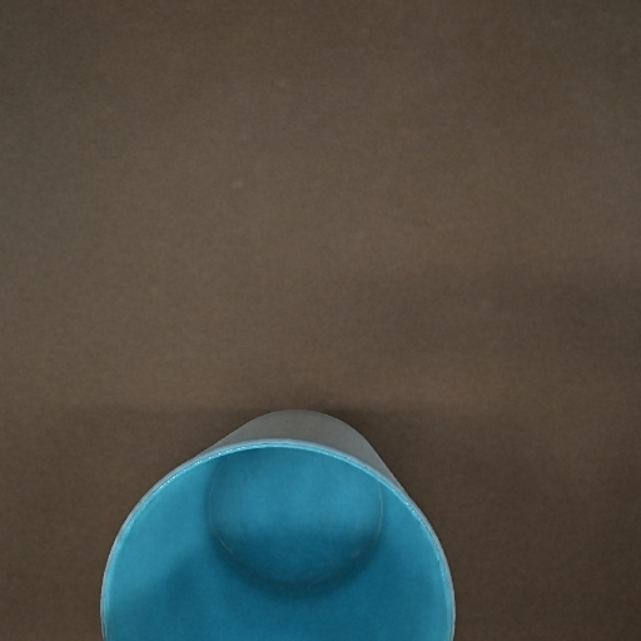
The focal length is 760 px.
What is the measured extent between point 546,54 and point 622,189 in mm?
47

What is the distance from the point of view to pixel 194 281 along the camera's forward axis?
0.237 metres

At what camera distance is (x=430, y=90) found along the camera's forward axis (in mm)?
232

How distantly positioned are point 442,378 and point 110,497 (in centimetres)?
11.1

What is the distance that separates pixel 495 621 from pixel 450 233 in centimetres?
12.3

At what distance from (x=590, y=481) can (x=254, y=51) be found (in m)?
0.168

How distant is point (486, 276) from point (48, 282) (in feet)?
0.446

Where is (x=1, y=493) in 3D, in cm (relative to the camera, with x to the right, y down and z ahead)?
(-10.1, 5.5, 24.3)

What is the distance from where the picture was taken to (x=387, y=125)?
0.232m

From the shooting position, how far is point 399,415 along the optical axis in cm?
23.8

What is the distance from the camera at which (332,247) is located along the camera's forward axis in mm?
235

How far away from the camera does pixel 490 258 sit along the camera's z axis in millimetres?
234

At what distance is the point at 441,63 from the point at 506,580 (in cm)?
16.2

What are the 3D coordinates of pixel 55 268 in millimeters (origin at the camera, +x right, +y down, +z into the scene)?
(-82, -16, 238)

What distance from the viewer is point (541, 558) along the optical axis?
0.788 ft

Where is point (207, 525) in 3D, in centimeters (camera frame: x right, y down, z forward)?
(-3.5, 6.3, 23.3)

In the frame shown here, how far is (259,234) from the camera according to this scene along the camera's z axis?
23.5 centimetres

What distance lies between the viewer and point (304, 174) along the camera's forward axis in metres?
0.234
